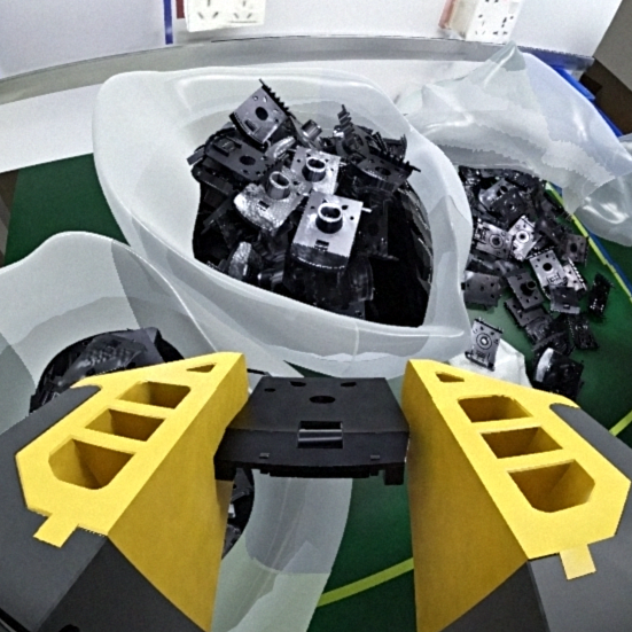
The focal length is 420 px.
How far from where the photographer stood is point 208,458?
7.1cm

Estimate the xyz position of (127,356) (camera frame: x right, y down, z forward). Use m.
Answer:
(-0.105, 0.026, 0.220)

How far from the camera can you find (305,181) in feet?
0.986

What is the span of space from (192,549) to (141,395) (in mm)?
30

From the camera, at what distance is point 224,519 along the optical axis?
84 mm

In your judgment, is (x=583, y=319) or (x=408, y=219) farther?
(x=583, y=319)

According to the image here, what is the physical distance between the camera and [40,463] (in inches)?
1.76

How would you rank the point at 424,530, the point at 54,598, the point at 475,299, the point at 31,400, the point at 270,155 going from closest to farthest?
the point at 54,598, the point at 424,530, the point at 31,400, the point at 270,155, the point at 475,299

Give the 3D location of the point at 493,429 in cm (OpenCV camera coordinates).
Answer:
(2.7, 1.9, 6.0)

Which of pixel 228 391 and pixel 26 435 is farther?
pixel 228 391

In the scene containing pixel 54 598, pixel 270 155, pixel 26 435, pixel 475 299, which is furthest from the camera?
pixel 475 299

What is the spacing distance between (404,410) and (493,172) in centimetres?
53.3

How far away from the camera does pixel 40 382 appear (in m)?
0.255

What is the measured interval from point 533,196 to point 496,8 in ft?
0.866

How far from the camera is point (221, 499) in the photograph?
0.081 meters

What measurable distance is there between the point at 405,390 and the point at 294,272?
20.8 cm

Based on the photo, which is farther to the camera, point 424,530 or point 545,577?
point 424,530

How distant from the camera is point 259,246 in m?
0.290

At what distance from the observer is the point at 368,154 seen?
1.084 feet

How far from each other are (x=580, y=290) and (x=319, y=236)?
0.410 m

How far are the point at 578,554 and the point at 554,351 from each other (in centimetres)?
43.4

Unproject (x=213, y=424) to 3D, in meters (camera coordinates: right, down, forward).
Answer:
(-0.018, 0.020, 0.074)

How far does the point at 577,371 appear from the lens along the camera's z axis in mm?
394
